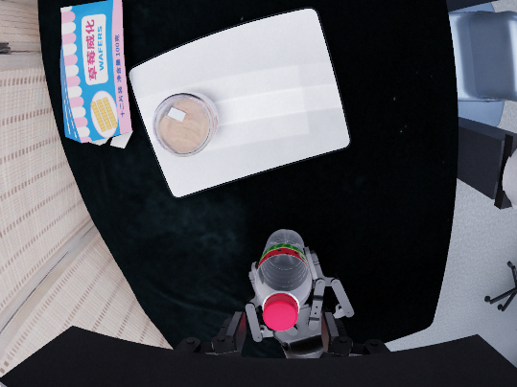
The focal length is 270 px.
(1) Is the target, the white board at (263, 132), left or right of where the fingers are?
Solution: Left.
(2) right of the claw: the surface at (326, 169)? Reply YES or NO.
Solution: YES.
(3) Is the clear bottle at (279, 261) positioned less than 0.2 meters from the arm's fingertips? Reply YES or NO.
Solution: YES.
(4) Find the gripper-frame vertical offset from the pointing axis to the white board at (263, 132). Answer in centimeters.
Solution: Up by 18 centimeters.
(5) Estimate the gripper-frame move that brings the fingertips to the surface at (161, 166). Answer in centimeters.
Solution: Left by 20 centimeters / up by 13 centimeters / forward by 22 centimeters.
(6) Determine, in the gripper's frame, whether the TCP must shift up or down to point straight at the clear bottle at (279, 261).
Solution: Up.
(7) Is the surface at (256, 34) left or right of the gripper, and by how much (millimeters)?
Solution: Left by 42 millimeters.
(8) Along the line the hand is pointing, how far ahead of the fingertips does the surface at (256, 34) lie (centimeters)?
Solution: 17 centimeters.
